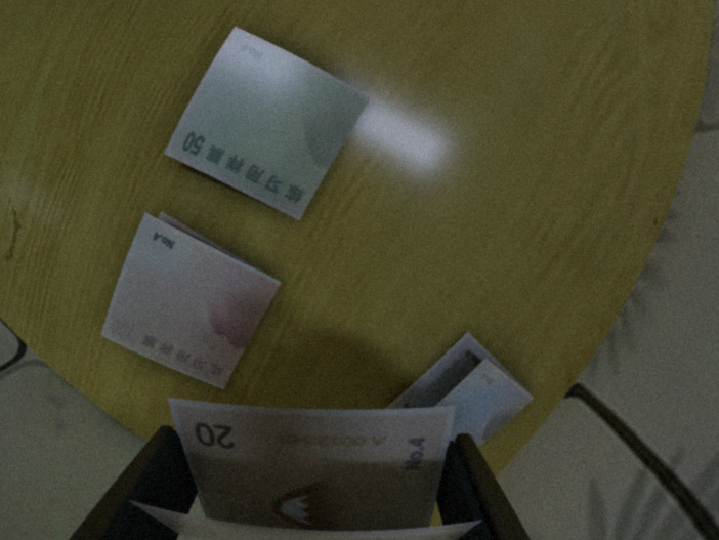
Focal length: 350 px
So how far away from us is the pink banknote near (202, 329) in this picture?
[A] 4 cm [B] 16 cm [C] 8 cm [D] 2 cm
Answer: B
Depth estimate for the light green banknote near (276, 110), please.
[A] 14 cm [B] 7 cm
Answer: A
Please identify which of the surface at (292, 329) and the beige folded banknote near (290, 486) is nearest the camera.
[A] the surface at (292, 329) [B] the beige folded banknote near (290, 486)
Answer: B
